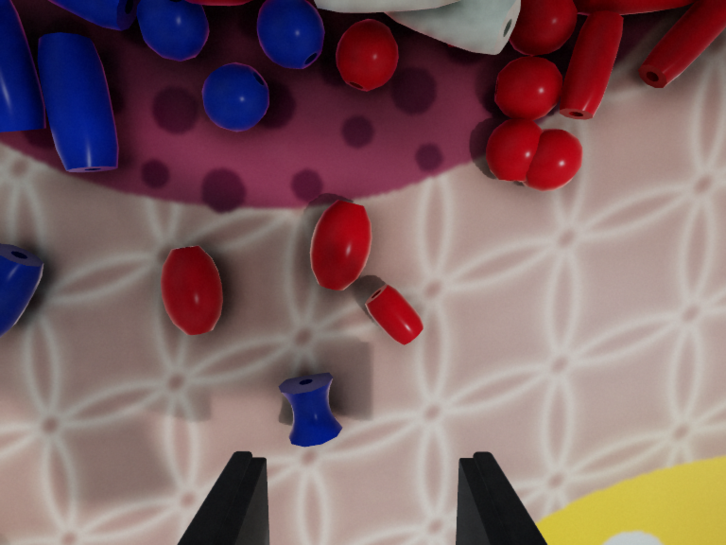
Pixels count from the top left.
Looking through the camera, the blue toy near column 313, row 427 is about 13.0 cm away.
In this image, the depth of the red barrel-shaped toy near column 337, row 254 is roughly 12.0 cm.
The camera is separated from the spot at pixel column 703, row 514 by 14.8 cm.
